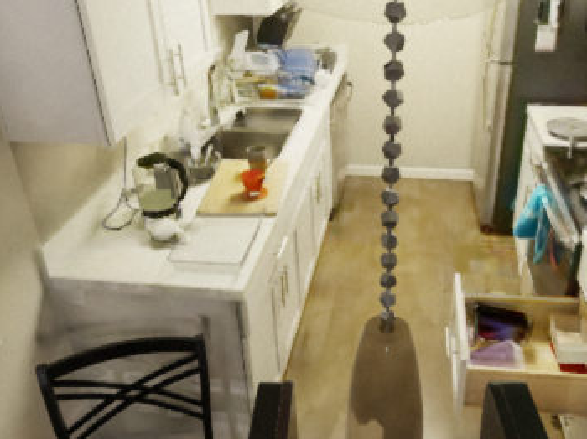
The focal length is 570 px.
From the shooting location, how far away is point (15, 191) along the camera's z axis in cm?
173.0

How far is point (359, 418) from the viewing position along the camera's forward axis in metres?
0.112

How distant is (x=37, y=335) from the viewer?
1.885 m

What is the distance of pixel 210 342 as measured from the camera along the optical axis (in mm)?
1930

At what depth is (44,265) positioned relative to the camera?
6.119 ft

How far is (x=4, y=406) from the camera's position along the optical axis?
1764 millimetres

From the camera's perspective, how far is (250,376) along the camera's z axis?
198.0cm

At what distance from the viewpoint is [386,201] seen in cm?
9.1
